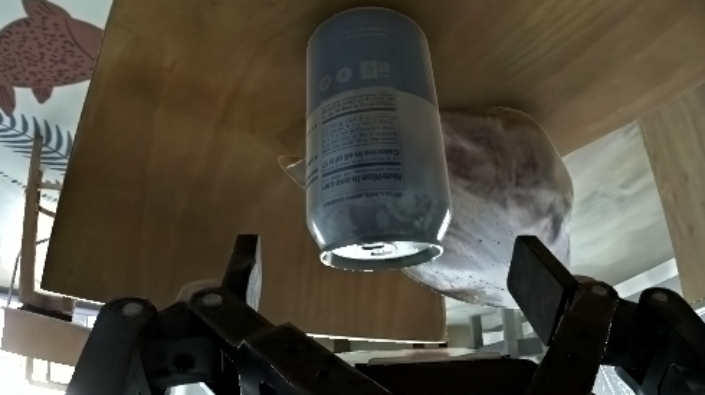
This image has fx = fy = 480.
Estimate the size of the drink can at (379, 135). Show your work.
Real size ≈ 12.9 cm
Edges: (379, 7), (379, 270)
Size in pixels = 270 − 7 = 263 px
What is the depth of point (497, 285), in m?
0.271
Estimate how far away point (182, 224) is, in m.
0.332
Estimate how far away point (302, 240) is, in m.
0.381
